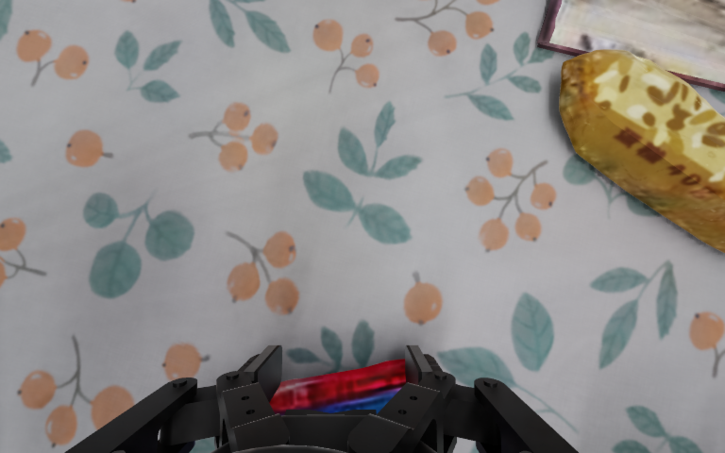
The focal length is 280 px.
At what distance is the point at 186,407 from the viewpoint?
4.18 inches

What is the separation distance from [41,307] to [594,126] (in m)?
0.363

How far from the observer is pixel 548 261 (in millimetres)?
184

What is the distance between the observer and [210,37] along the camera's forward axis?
0.195 meters

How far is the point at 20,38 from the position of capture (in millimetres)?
193

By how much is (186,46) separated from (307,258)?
16.8 centimetres

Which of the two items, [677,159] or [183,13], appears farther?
[183,13]

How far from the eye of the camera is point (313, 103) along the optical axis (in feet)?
0.629

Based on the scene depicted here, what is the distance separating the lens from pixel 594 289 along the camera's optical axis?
183 mm

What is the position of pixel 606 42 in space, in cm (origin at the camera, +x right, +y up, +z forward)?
(16.5, 12.4, 19.0)

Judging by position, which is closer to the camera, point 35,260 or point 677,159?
point 677,159

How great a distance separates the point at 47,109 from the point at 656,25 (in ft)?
1.362

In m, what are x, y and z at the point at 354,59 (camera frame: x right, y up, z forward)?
(-0.006, 0.115, 0.194)

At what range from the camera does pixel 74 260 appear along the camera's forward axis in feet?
0.594

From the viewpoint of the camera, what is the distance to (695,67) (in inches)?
7.46

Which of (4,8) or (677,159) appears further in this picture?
(4,8)

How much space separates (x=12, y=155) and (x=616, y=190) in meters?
0.403
